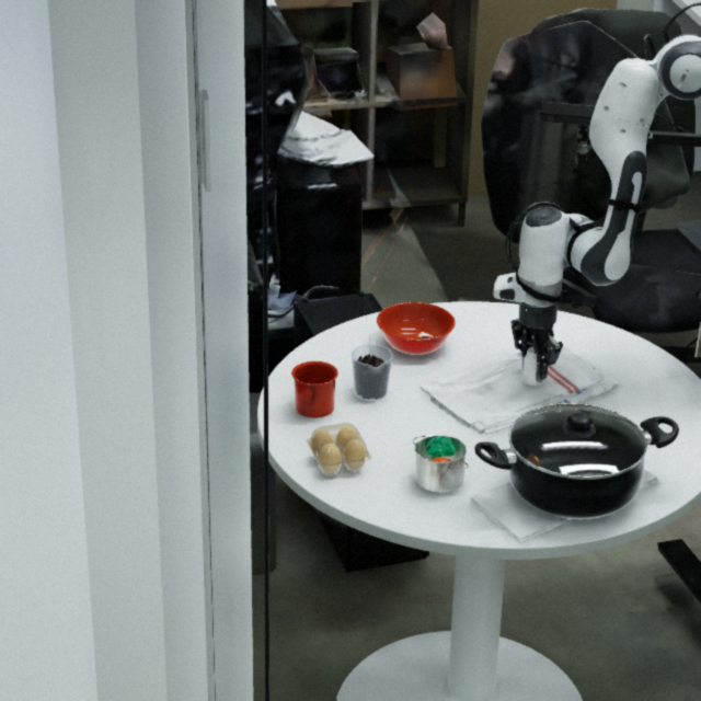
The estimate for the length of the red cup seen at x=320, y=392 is 0.1 m.
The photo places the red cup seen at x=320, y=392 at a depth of 3.5 m.
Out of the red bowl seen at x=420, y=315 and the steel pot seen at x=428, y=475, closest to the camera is the steel pot.
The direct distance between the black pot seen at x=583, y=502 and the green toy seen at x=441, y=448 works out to 0.3 m.
